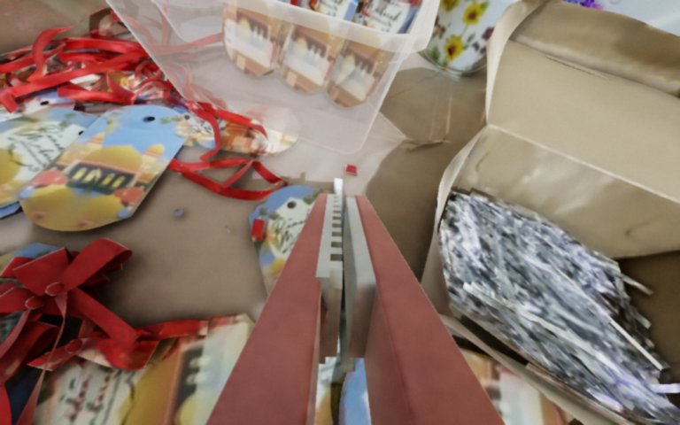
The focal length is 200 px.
How far up or down in the gripper frame must the TCP shift to be aligned with the silver foil twist ties @ 526,276? -> That's 46 mm down, gripper frame.
Based on the wrist camera, what up or down move of the end effector aligns it with the gift tag @ 19,136? -> It's 26 mm up.
Quick one: lateral offset from the jaws to the silver foil twist ties @ 526,276? -> I'd say 104 mm right.
Still short of the gift tag @ 19,136 after the jaws advance 30 mm straight ahead? (yes/no) -> yes
